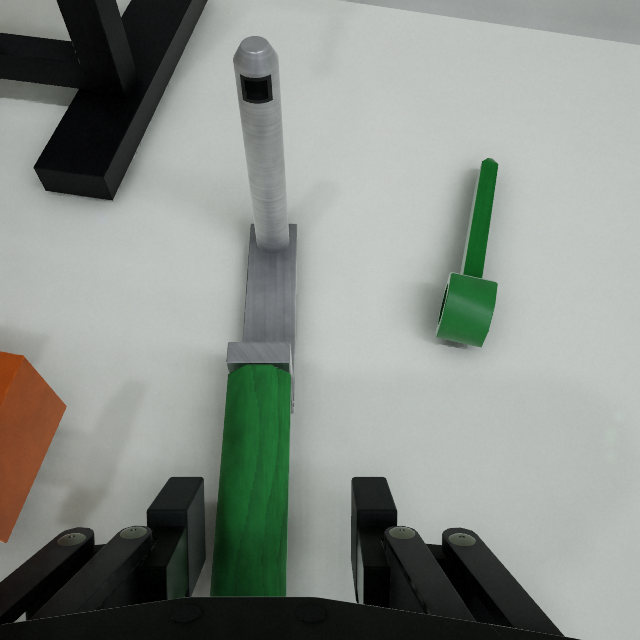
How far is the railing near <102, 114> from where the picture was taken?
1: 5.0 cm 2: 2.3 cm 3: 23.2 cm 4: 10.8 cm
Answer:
3: 23.2 cm
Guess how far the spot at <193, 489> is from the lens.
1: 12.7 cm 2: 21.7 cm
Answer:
1: 12.7 cm
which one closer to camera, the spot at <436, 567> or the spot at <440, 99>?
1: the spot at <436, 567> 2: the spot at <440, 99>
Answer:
1: the spot at <436, 567>
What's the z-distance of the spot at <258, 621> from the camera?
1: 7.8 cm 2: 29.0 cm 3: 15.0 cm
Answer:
1: 7.8 cm
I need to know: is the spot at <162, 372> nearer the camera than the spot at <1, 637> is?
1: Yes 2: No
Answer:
2: No
